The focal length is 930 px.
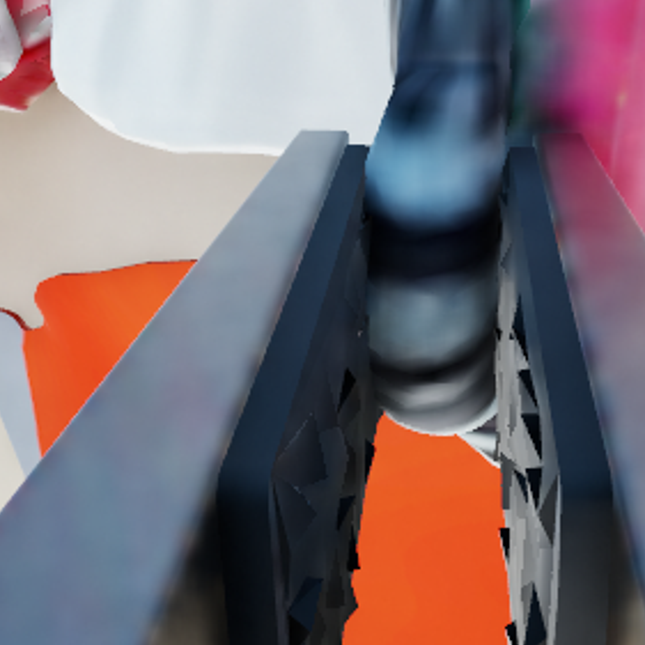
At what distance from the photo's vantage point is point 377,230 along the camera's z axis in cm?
6.6

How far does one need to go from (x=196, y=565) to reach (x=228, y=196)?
9.64 inches

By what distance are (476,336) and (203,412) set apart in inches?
1.41

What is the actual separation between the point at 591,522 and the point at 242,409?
1.5cm

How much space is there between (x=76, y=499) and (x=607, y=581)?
20 millimetres

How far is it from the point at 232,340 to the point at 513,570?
2.4cm

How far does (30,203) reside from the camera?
1.125ft

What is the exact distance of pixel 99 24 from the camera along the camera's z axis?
0.227m

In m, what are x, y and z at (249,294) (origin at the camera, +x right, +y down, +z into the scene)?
(-0.004, -0.001, 0.048)

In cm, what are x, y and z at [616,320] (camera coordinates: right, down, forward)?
(1.4, 0.0, 4.4)

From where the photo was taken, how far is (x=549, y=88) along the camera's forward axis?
2.82 inches

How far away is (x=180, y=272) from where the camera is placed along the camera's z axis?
0.296 m

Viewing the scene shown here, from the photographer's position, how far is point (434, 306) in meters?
0.066

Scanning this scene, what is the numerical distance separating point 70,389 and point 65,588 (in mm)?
344

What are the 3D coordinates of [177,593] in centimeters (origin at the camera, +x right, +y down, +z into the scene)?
(-0.5, 0.9, 3.2)

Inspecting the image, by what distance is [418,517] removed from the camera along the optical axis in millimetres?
265

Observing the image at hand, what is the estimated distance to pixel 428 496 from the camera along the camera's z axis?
0.259 m

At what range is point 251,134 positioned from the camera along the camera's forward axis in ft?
0.697
